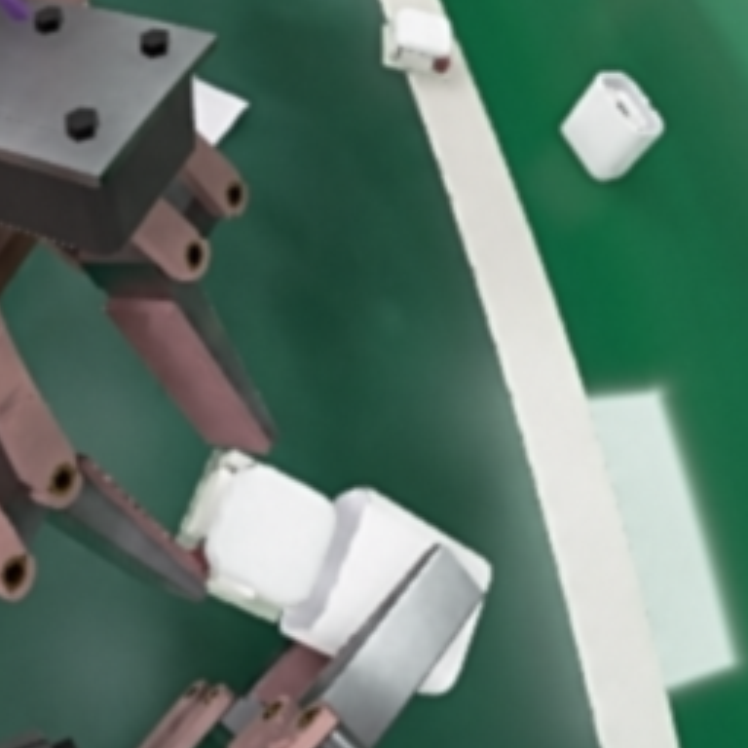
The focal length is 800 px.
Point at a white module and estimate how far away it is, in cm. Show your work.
Location: (267, 515)
Edge pixels: (190, 507), (321, 566)
Size in pixels = √((321 − 190)² + (566 − 507)²) = 144 px
True size ≈ 3.8 cm
Distance from the camera = focal length × true size ÷ size in pixels = 800 × 3.8 ÷ 144 = 21.1 cm
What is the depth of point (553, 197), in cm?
40.5
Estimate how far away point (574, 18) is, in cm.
47.0
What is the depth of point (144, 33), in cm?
8.2
